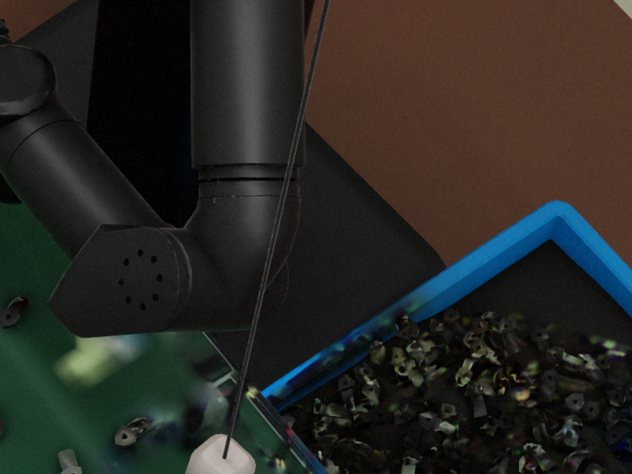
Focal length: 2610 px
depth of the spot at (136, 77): 9 ft
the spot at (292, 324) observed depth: 10 ft
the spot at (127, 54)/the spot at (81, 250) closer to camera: the spot at (81, 250)
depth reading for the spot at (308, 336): 10 ft
